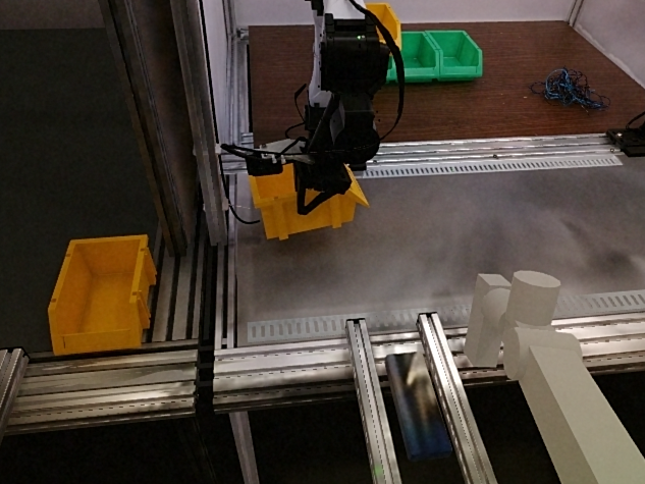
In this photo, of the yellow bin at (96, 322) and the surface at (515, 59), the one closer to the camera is the yellow bin at (96, 322).
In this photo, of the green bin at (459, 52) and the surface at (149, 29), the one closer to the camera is the surface at (149, 29).
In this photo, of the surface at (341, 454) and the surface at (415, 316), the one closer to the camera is the surface at (415, 316).
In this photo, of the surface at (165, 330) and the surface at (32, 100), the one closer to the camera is the surface at (165, 330).
